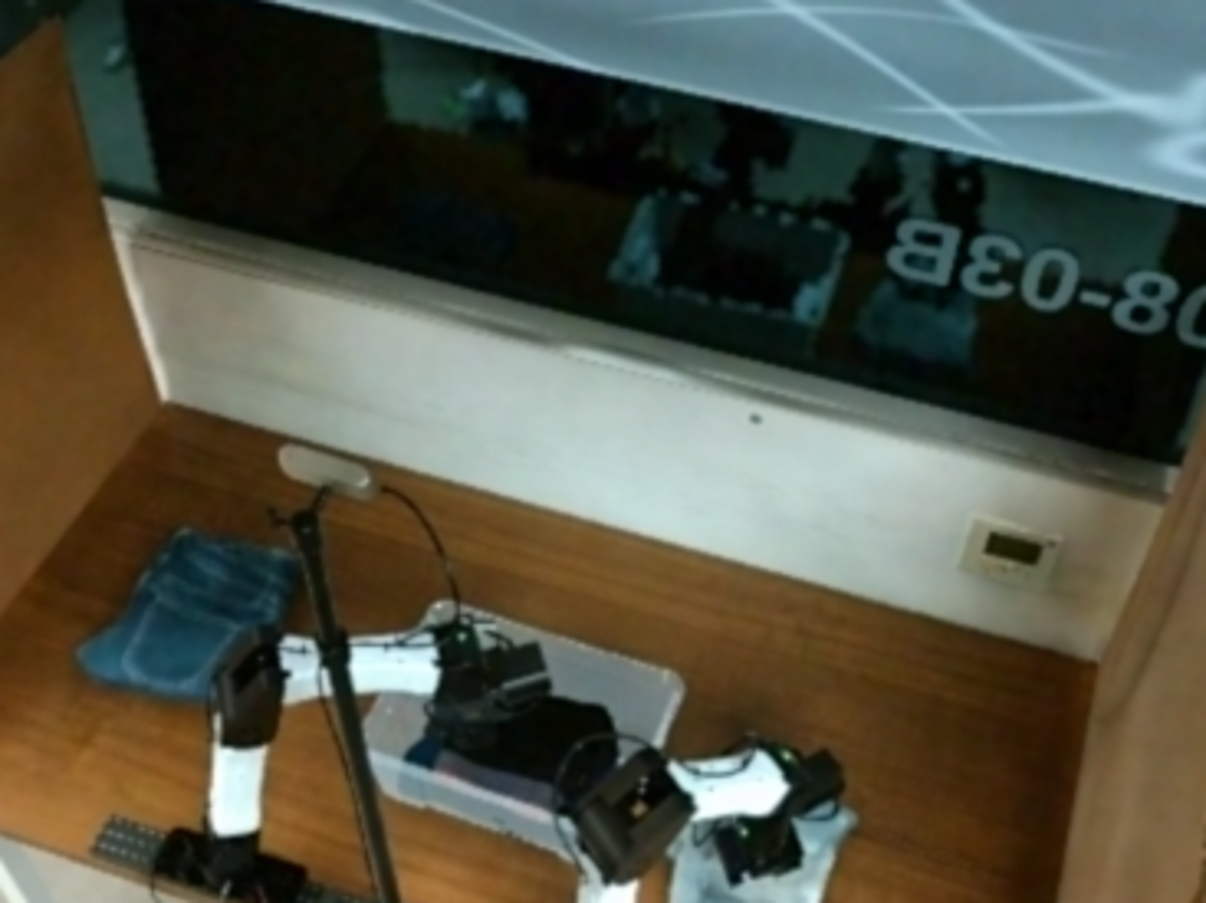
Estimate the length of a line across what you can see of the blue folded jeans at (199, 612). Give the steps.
True span ≈ 28.7 cm
Endpoints: (138, 689), (254, 545)
Span in the image = sqrt((254 - 138)^2 + (689 - 545)^2) = 185 px
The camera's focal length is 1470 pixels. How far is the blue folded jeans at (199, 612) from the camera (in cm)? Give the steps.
Depth = focal length * true span / span in the image = 1470 * 28.7 / 185 = 228.0 cm
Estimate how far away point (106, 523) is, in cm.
237.8
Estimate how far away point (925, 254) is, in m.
1.872
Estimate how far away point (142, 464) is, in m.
2.463
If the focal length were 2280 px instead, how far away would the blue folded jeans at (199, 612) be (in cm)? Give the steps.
Depth = focal length * true span / span in the image = 2280 * 28.7 / 185 = 353.7 cm
